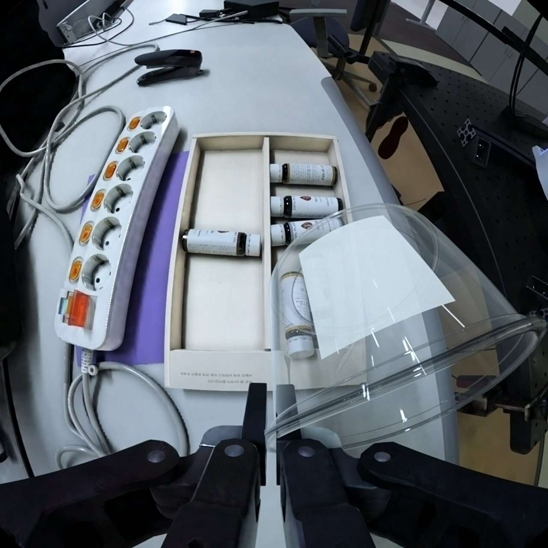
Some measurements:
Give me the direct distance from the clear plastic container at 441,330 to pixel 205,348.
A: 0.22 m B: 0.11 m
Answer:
A
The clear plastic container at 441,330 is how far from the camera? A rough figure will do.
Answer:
0.05 m
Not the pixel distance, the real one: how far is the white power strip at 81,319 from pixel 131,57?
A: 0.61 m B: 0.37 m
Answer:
A
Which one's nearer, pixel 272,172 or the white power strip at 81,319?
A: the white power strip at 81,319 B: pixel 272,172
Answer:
A
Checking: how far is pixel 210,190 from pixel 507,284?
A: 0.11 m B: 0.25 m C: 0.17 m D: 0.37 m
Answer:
D
